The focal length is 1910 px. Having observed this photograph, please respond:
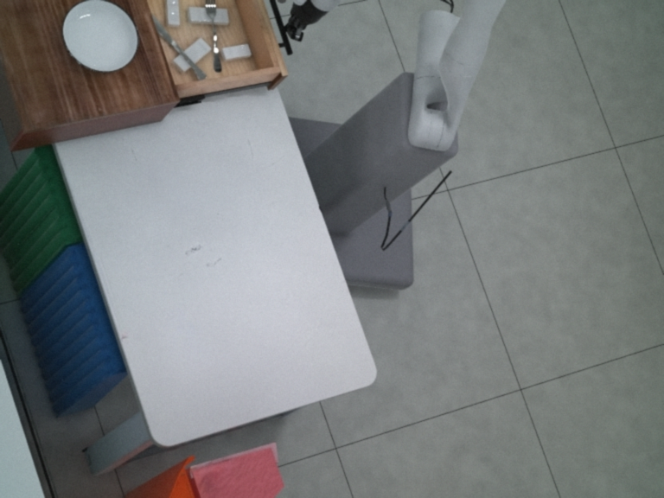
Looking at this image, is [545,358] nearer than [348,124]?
No

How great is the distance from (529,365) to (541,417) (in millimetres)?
148

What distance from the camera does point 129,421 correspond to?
172.01 inches

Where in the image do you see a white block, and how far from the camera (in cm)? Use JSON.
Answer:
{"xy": [197, 47], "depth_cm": 450.3}

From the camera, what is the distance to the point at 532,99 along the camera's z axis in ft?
18.180

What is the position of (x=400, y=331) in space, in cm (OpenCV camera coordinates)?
(18.6, 22.3, 514.9)

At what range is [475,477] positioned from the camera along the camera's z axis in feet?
16.768

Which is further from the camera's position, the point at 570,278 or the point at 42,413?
the point at 570,278

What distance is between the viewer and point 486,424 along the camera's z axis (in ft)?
16.962

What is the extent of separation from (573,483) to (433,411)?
45.4 cm

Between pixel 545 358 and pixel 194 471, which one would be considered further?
pixel 545 358

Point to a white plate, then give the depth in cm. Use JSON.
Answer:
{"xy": [111, 40], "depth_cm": 431.6}

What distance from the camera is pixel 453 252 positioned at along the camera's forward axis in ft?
17.343

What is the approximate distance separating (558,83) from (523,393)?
96.1 cm

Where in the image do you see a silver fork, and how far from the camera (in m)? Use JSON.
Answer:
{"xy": [216, 61], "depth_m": 4.525}

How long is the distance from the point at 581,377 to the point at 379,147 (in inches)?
44.78

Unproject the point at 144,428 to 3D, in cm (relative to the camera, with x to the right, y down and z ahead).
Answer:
(-42.1, 40.4, 429.2)

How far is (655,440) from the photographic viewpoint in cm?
537.0

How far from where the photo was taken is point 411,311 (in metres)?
5.179

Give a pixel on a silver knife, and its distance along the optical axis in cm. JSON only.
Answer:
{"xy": [159, 27], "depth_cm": 448.7}

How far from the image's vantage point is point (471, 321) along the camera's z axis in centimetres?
524.6
